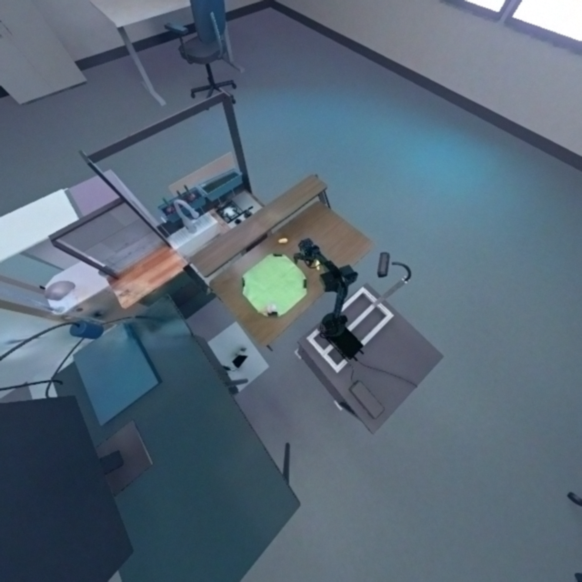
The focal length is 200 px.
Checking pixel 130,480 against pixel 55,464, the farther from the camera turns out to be pixel 130,480.
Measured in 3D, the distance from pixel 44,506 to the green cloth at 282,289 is 94 cm.
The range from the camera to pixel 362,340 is 92 cm.
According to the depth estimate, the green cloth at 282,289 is 99 cm from the camera.
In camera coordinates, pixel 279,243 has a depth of 110 cm.
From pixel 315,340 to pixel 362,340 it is 21 cm.
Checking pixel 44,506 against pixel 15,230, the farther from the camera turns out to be pixel 15,230.
